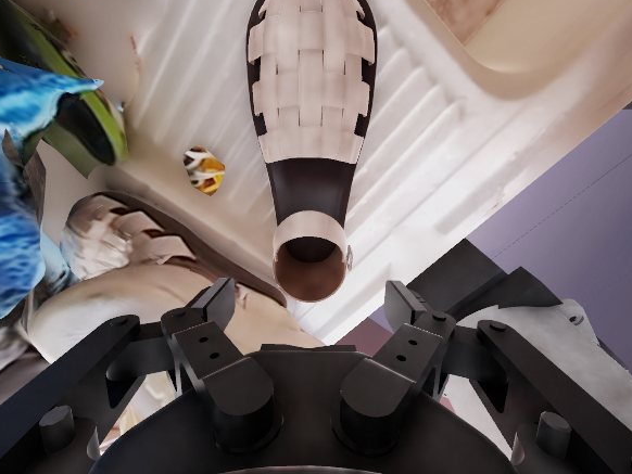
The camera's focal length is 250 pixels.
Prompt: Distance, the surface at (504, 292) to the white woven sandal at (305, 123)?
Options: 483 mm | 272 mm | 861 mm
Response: 272 mm

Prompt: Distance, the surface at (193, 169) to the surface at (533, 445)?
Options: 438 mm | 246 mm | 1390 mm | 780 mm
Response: 246 mm

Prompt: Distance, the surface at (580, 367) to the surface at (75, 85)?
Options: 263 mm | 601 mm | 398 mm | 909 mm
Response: 398 mm

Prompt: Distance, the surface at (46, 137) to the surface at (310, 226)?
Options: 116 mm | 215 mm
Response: 215 mm

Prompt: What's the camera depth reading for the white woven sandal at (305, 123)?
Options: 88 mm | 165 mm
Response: 165 mm

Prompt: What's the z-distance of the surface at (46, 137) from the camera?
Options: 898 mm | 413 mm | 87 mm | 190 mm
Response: 190 mm

